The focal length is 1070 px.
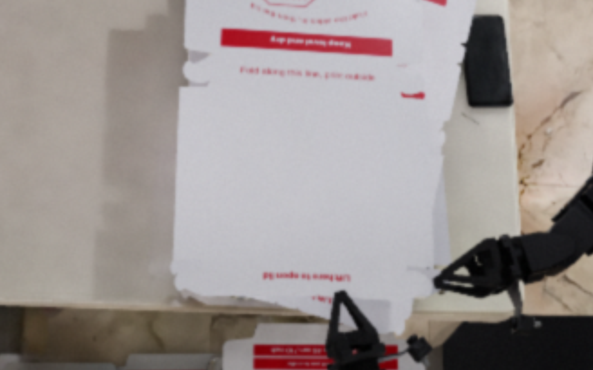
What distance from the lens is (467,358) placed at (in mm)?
2189

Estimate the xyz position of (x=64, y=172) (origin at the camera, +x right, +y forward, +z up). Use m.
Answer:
(-0.359, 1.675, 0.020)

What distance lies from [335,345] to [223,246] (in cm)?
21.0

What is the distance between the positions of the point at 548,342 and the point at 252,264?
3.224 feet

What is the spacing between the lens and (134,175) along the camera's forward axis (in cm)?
168.9

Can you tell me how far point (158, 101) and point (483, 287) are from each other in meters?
0.60

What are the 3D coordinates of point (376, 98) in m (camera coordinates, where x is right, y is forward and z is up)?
(0.119, 1.576, 0.128)

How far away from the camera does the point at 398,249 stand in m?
1.50

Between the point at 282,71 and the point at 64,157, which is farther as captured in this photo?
the point at 64,157

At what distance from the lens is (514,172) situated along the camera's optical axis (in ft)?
5.86

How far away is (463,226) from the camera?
1744 millimetres

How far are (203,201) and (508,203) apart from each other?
1.818 feet

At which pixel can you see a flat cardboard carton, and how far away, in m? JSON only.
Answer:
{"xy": [295, 204], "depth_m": 1.501}

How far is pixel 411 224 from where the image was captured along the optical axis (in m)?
1.52

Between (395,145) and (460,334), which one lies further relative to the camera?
(460,334)

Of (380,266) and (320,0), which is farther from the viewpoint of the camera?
(320,0)

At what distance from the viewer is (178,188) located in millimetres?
1499

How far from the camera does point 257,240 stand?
147.8 cm
